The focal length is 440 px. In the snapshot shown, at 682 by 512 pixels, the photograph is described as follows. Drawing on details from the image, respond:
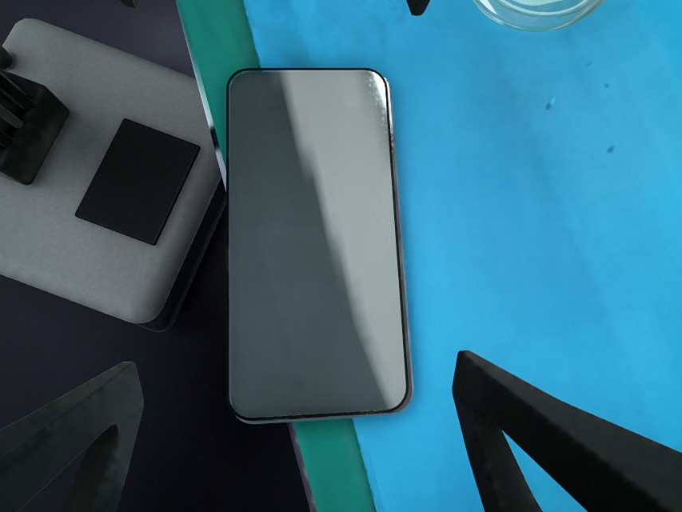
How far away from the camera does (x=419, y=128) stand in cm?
20.5

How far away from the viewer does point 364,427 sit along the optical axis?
17.9 cm

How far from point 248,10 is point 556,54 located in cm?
15.3

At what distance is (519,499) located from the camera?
92 millimetres

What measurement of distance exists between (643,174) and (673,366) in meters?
0.089

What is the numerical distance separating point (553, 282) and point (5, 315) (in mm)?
1082

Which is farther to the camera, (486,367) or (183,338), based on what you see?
(183,338)

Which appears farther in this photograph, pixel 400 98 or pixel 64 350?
pixel 64 350

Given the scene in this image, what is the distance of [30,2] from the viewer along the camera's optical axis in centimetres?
104.9

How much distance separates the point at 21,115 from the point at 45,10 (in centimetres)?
54.2

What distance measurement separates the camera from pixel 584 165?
0.209 meters

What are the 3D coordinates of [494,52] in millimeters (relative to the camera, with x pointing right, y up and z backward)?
(76, 100, -216)

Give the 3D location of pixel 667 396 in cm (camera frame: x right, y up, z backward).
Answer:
(14.2, -6.1, -19.1)

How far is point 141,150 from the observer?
2.574ft

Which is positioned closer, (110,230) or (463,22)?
(463,22)

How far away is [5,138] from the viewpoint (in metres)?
0.673

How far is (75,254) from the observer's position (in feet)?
2.456
